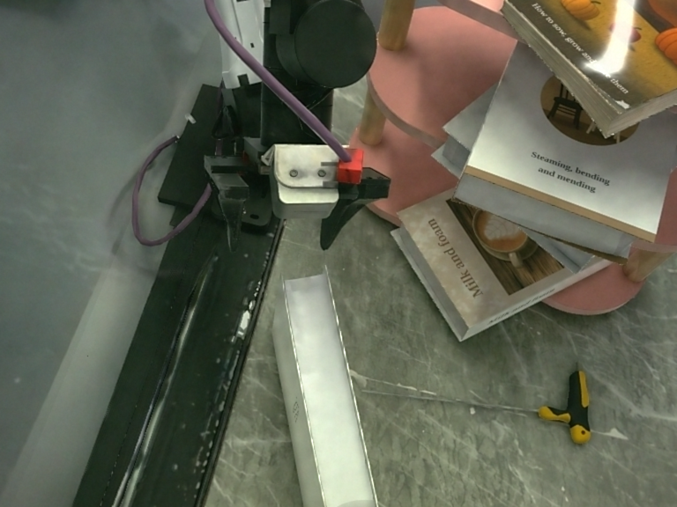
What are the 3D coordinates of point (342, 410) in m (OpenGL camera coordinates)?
(0.003, -0.135, -0.571)

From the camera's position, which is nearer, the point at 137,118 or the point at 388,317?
the point at 388,317

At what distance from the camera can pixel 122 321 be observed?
0.739 meters

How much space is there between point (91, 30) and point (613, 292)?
76.8 cm

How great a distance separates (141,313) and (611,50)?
54.0 cm

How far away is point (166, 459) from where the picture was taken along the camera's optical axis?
0.679 m

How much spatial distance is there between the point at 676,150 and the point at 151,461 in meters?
0.594

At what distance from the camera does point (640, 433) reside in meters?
0.742

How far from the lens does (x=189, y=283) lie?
2.509ft

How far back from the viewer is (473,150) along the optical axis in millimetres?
544

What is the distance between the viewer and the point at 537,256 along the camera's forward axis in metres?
0.745

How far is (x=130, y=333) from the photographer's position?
0.734 m

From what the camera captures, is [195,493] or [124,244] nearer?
[195,493]

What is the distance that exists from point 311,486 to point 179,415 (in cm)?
17.9

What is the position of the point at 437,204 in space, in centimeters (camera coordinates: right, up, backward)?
(11.4, 5.6, -76.5)

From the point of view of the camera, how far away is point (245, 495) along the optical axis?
67.4 cm

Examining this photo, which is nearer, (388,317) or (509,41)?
(509,41)
